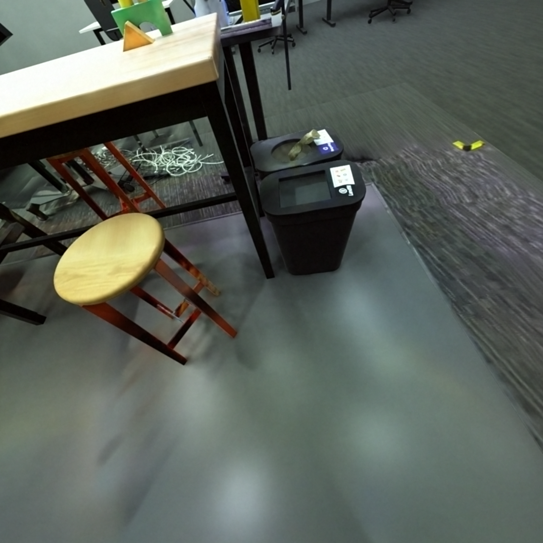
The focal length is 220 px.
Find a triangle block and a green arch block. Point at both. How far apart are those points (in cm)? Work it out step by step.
Triangle block: pixel (135, 37), depth ≈ 65.8 cm
Green arch block: pixel (121, 16), depth ≈ 65.0 cm
Difference across the image ≈ 6.6 cm
Depth difference = 65.8 - 65.0 = 0.8 cm
Distance = √(difference across the image² + depth difference²) = √(6.6² + 0.8²) = 6.6 cm
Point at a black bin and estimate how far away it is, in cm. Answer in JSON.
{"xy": [309, 248], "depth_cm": 101.8}
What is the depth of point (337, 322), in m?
1.062
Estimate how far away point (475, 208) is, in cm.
128.4
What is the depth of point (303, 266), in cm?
115.1
